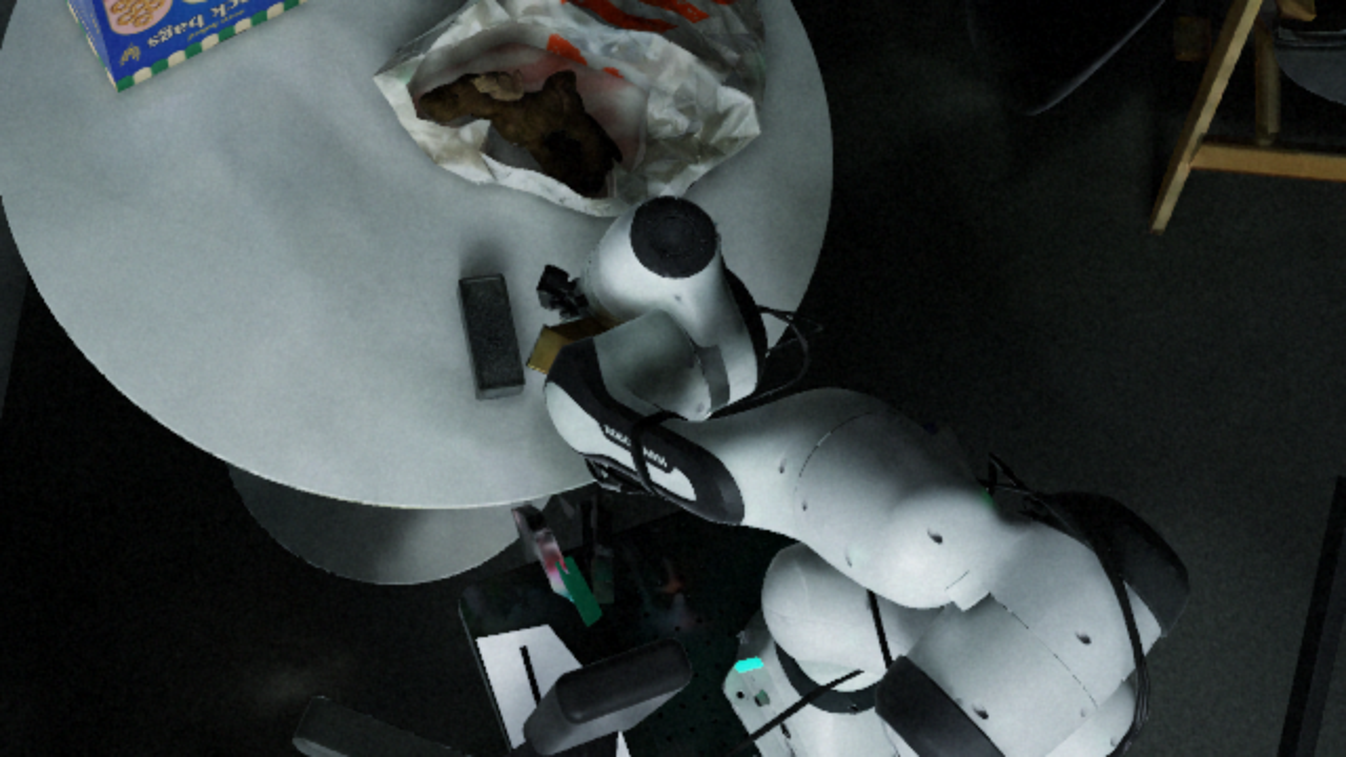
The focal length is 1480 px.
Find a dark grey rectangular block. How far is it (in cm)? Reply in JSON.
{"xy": [497, 375], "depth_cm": 150.0}
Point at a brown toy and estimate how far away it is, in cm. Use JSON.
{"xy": [560, 131], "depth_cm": 161.8}
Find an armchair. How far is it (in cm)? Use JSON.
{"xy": [1302, 34], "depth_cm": 271.4}
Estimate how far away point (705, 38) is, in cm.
165.6
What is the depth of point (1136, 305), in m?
3.000
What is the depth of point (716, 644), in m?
1.557
